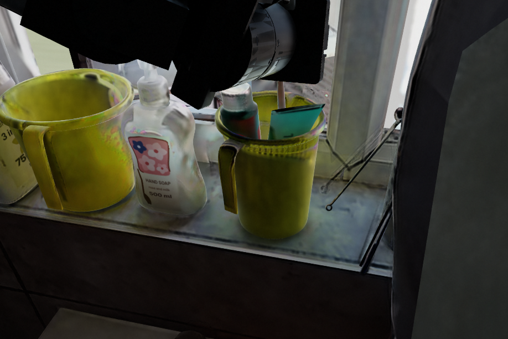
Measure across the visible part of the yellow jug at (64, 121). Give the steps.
Physical size ≈ 17.4 cm
Edge pixels: (64, 70), (64, 209)
Size in pixels = 209 - 70 = 139 px
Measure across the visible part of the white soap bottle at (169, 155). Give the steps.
Physical size ≈ 7.0 cm
Edge pixels: (132, 162), (194, 152)
Size in pixels = √((194 - 132)² + (162 - 152)²) = 63 px
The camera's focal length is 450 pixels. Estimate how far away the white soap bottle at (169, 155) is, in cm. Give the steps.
Distance from the camera = focal length · physical size / size in pixels = 450 · 7.0 / 63 = 50.0 cm
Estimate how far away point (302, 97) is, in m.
0.472
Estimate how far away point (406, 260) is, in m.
0.360
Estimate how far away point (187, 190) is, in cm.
51.4
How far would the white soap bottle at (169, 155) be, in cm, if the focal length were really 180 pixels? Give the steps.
Distance from the camera = focal length · physical size / size in pixels = 180 · 7.0 / 63 = 20.0 cm
